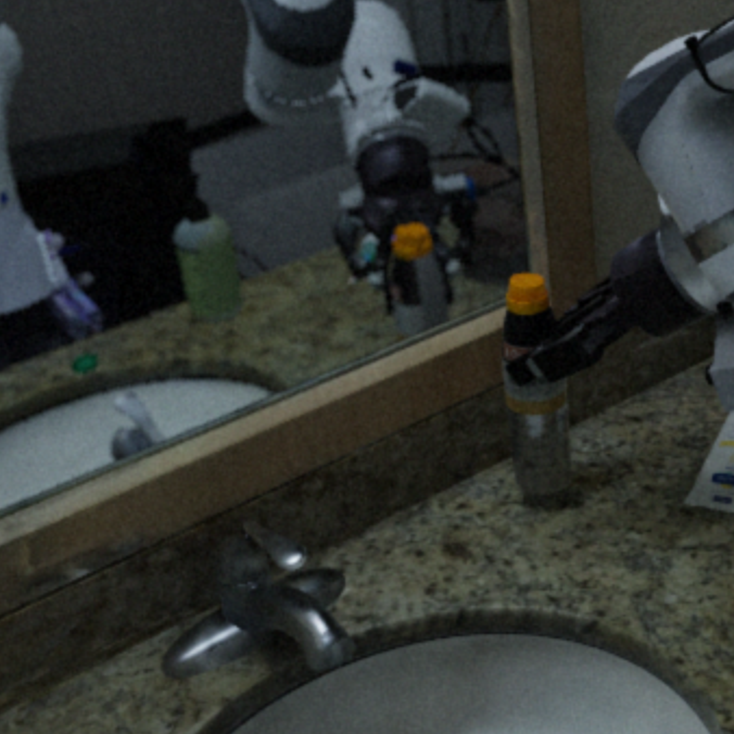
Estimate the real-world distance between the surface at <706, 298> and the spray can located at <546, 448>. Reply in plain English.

21.8 centimetres or so.

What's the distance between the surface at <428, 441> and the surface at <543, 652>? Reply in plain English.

It's about 21.1 centimetres.

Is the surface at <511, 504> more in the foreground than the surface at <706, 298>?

no

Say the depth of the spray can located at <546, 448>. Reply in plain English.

It's 101.9 centimetres away.

